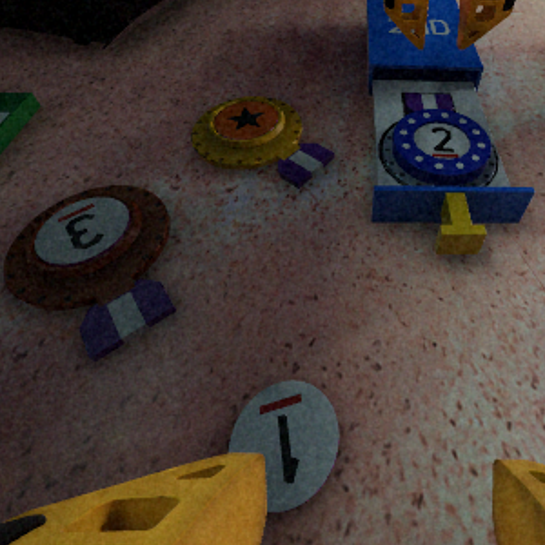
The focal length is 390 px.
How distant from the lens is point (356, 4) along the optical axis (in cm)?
35.3

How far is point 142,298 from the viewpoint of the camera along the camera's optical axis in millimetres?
212

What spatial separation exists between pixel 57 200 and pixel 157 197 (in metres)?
0.057

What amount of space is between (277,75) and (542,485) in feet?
1.010

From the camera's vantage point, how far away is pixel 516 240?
0.637ft

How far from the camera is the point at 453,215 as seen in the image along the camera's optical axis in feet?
0.584

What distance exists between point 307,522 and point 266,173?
0.547ft

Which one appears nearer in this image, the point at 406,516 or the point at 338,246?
the point at 406,516

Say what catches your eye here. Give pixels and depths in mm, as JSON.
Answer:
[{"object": "gold medal", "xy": [300, 173], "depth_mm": 235}, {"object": "bezel", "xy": [475, 162], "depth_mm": 196}, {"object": "bronze medal", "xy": [117, 298], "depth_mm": 214}]

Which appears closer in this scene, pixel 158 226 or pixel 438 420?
pixel 438 420

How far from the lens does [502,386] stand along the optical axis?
0.546 ft

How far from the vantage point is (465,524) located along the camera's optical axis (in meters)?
0.152

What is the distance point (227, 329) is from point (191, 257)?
4.6cm

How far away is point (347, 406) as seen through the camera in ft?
0.581

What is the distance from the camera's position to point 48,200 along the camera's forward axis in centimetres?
26.0

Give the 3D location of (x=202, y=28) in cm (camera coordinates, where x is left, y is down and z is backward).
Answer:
(6.6, -23.2, -35.2)

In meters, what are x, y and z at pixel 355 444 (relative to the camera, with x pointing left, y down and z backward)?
(-0.036, 0.061, -0.171)

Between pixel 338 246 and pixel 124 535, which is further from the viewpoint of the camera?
pixel 338 246
